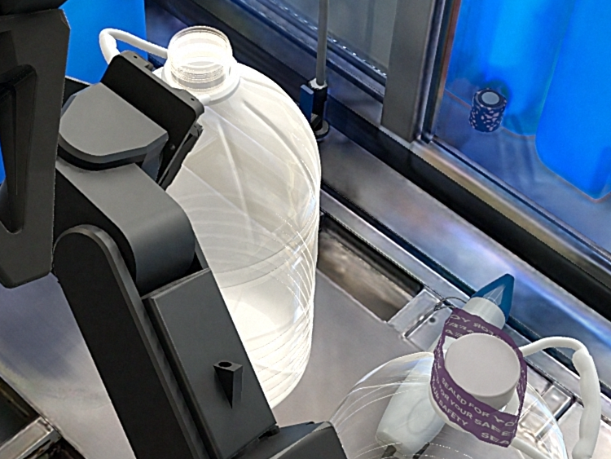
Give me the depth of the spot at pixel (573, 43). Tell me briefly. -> Somewhere near 125 centimetres.
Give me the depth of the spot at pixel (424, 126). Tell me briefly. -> Somewhere near 135 centimetres.
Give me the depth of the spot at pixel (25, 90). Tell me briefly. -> Somewhere near 35 centimetres.
